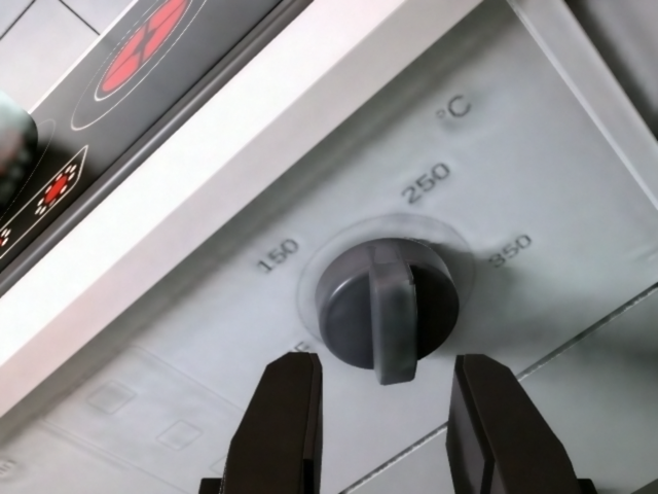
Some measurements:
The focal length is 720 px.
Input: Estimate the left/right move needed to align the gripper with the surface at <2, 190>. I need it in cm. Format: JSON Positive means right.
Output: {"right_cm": -13.9}
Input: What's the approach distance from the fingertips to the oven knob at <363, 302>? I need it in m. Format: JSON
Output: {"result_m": 0.029}
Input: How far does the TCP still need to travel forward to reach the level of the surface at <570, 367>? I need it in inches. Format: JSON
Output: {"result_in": 2.3}
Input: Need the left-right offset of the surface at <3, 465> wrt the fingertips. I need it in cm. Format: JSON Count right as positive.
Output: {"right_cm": -11.5}
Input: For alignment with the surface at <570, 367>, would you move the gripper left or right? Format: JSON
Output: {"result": "right"}
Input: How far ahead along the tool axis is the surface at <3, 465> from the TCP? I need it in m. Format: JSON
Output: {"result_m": 0.036}
